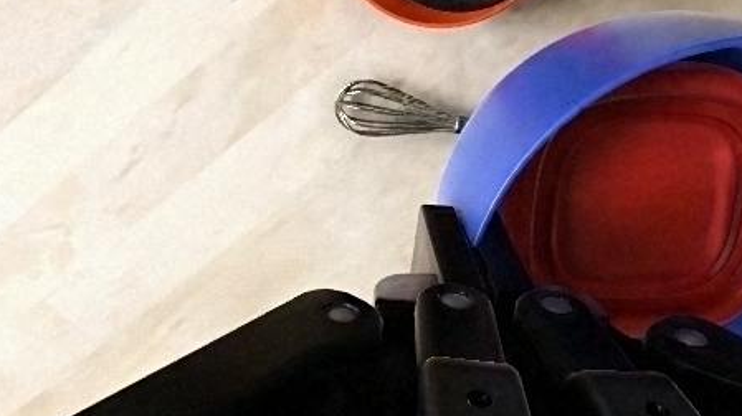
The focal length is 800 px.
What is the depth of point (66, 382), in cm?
36.3
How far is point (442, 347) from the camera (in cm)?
10.8
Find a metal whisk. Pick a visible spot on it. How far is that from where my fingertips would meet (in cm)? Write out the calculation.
Where the fingertips would meet: at (452, 250), depth: about 16.8 cm
Metal whisk: at (455, 127), depth: about 31.4 cm
Ahead = object depth - fingertip depth = 31.4 - 16.8 = 14.6 cm
Right of the fingertips: about 2.3 cm
Down from the fingertips: about -2.4 cm
Distance = sqrt(ahead^2 + right^2 + down^2) = sqrt(14.6^2 + 2.3^2 + (-2.4)^2) = 15.0 cm
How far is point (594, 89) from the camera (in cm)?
14.3
